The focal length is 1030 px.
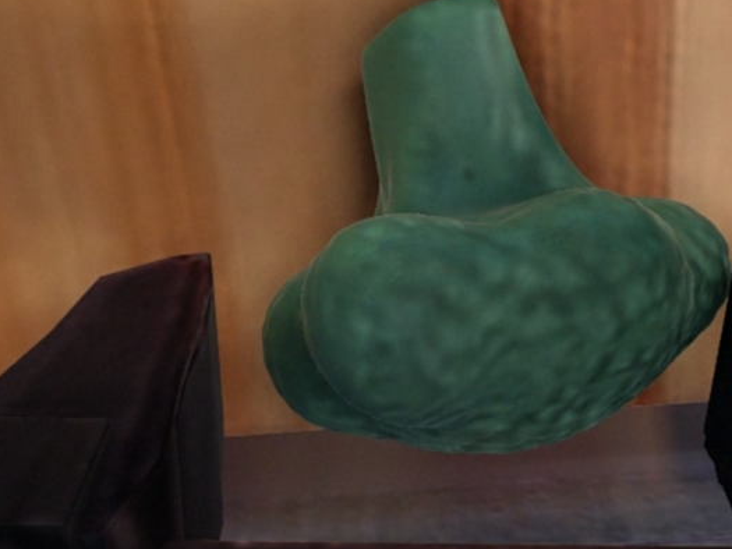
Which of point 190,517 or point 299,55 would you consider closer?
point 190,517

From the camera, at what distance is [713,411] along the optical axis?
114 millimetres

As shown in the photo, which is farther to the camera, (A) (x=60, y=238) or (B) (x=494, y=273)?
(A) (x=60, y=238)

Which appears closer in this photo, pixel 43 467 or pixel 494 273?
pixel 43 467

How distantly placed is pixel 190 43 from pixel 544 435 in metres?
0.066

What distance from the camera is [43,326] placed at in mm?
149

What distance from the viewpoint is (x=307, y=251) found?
0.143 meters

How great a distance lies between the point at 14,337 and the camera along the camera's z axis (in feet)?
0.493

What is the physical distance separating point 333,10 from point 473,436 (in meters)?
0.057

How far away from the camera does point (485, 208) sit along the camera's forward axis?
0.107 m

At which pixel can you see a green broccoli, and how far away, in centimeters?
(442, 280), 9.2 centimeters

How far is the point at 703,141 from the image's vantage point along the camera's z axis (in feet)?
0.441

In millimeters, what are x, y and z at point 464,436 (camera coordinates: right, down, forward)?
(10, 17, 106)

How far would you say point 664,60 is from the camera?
130mm

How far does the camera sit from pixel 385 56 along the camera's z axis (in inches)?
4.59

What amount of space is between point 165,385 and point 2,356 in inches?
3.05

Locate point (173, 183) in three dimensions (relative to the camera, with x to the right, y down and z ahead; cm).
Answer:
(-2.6, -1.2, 13.9)
